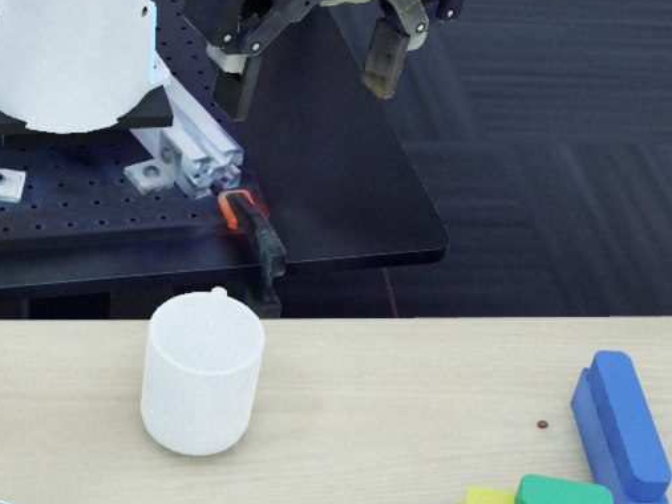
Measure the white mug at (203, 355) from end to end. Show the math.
Physical size: about 11.0 cm
Edges: (194, 454), (210, 293)
Size in the image = sqrt((210 - 194)^2 + (454 - 293)^2) = 162 px
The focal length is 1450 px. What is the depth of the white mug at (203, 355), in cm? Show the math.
Depth = focal length * physical size / size in the image = 1450 * 11.0 / 162 = 98.5 cm
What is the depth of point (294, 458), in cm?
101.6
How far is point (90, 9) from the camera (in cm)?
113.6
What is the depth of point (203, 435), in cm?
98.0
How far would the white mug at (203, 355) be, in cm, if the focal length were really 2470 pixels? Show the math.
Depth = focal length * physical size / size in the image = 2470 * 11.0 / 162 = 167.7 cm
